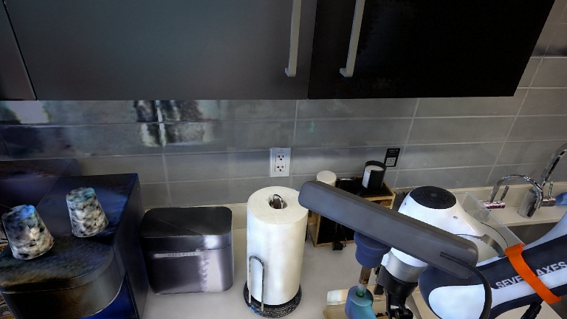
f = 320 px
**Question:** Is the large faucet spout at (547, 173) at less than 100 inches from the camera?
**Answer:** yes

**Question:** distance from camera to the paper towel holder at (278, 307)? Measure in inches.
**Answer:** 34.0 inches

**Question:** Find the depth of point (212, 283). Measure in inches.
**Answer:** 35.7 inches

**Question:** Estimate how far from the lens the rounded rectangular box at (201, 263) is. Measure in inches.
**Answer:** 34.0 inches

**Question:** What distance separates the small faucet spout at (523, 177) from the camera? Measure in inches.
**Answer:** 44.4 inches

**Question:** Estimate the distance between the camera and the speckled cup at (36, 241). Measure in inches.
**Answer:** 23.1 inches

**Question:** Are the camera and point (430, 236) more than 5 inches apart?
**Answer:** yes

